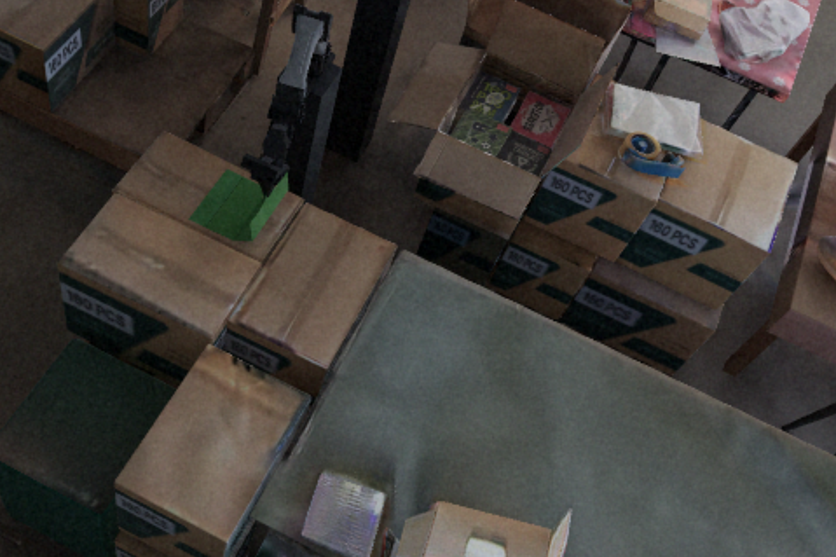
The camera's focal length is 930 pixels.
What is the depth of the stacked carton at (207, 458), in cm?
223.5
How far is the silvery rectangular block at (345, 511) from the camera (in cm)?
216.1
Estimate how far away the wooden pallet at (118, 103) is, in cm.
362.1
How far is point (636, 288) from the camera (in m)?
2.984
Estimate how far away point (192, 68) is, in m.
3.582
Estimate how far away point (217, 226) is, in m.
2.437
